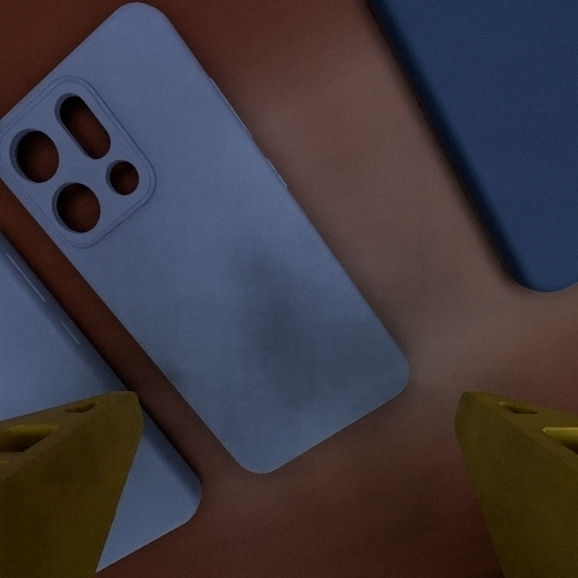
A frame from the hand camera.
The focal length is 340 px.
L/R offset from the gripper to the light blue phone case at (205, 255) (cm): 3 to the left
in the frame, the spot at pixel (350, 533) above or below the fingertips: below
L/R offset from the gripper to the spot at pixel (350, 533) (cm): 2 to the right
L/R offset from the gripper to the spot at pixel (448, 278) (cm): 5 to the right
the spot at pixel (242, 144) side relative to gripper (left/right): left
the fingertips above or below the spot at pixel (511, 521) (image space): above
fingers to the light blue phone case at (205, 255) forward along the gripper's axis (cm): 3
